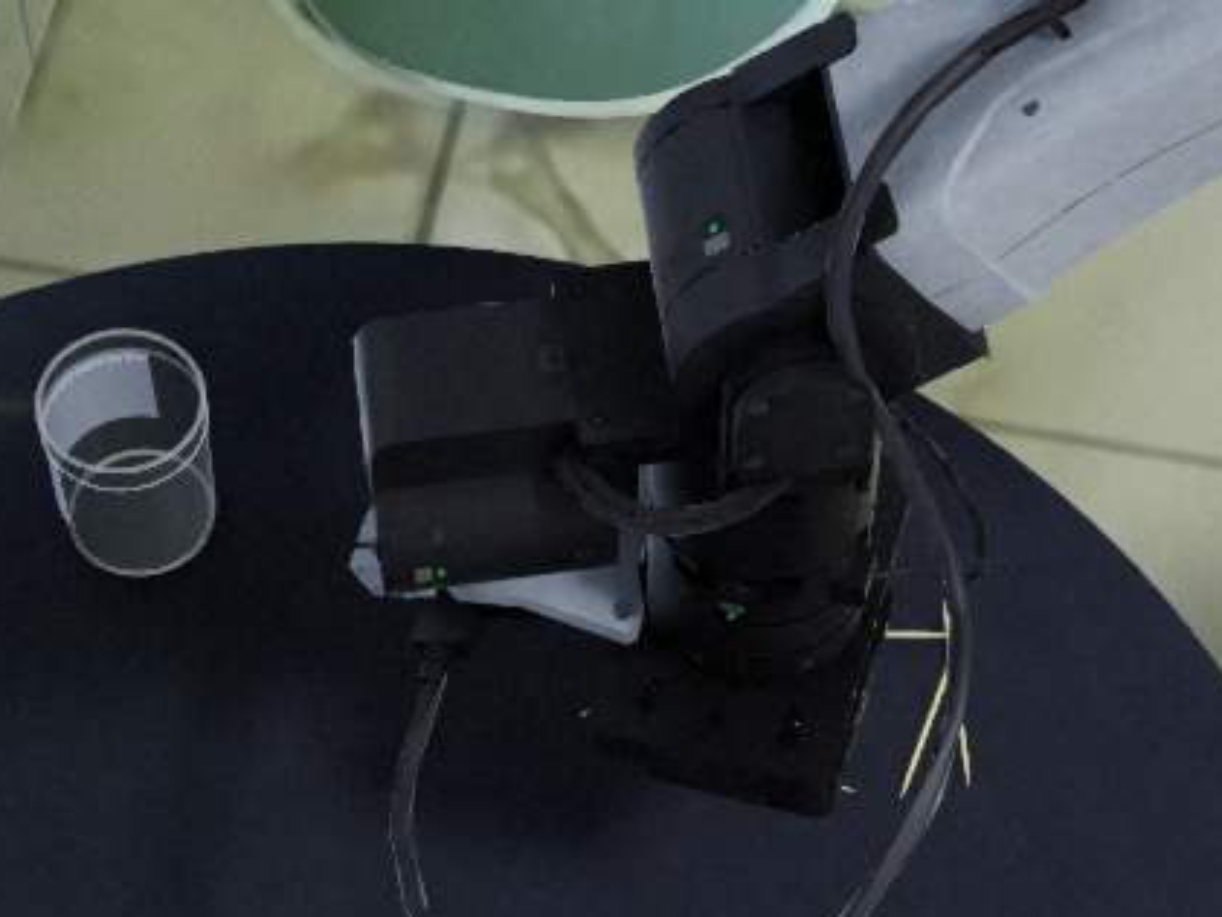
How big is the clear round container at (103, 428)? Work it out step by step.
Actual span ~ 7.5 cm
Edge pixels: (110, 331), (145, 573)
Span in pixels = sqrt((145 - 110)**2 + (573 - 331)**2) = 245 px
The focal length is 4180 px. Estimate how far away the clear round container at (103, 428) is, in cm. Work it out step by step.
Depth = focal length * actual span / span in pixels = 4180 * 7.5 / 245 = 128.0 cm
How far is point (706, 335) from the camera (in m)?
0.931
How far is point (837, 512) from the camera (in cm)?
102.0
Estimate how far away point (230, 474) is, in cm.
127.0
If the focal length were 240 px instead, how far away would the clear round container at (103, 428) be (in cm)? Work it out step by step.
Depth = focal length * actual span / span in pixels = 240 * 7.5 / 245 = 7.3 cm
